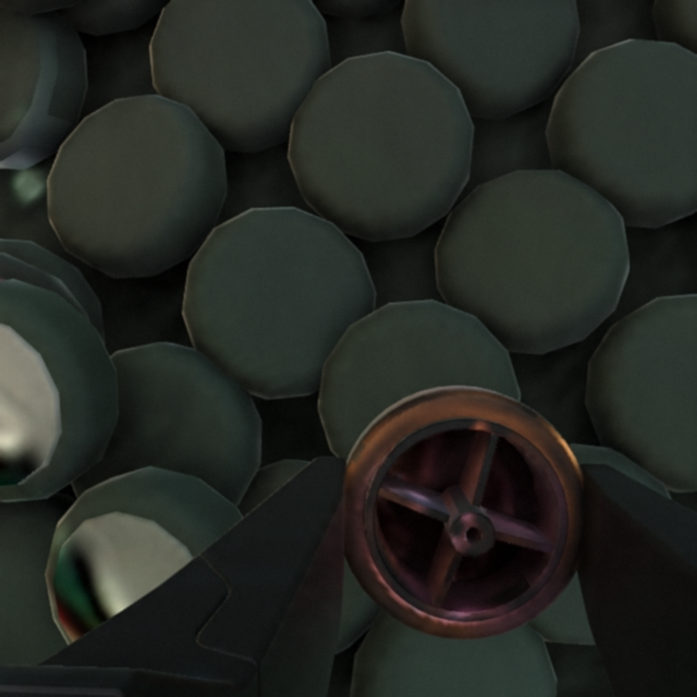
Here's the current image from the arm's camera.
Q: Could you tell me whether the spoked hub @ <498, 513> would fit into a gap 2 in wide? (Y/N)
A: Y
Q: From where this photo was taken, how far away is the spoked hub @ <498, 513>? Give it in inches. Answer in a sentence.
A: The camera is 4.3 in from the spoked hub @ <498, 513>.
